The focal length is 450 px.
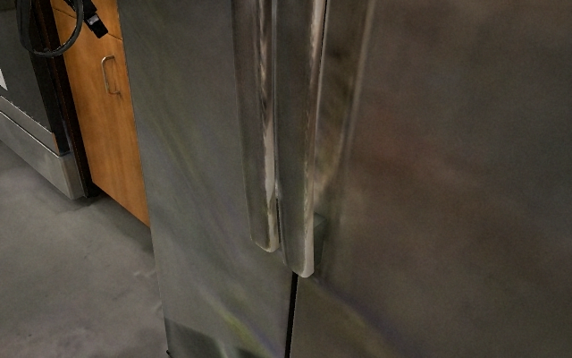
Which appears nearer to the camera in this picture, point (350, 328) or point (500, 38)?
point (500, 38)

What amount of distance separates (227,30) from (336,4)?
15.3cm

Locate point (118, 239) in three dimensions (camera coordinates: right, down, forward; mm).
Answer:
(-555, 200, 1507)

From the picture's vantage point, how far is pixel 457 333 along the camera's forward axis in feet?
1.368

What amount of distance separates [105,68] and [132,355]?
73.0 cm

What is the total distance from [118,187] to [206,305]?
2.591ft

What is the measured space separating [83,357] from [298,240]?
38.17 inches

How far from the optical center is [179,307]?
917 millimetres

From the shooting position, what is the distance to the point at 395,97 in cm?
35.7

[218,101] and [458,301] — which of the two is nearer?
[458,301]

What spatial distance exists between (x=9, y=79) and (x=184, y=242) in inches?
42.97

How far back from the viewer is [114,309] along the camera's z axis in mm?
1282

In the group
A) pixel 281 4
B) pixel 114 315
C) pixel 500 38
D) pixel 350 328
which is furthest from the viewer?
pixel 114 315

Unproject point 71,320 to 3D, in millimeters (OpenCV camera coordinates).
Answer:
(-588, 387, 1243)

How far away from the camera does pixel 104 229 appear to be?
1.541m

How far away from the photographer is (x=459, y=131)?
33.4 cm

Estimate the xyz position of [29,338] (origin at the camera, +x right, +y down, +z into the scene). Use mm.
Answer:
(-671, 418, 1192)

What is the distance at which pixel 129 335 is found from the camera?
121.8 cm

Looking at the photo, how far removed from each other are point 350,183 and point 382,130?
2.69 inches

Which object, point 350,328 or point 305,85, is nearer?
point 305,85

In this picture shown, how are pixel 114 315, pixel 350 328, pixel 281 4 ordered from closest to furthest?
pixel 281 4, pixel 350 328, pixel 114 315

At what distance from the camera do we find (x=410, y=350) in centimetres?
46.7

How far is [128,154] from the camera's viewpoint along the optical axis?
4.282 feet
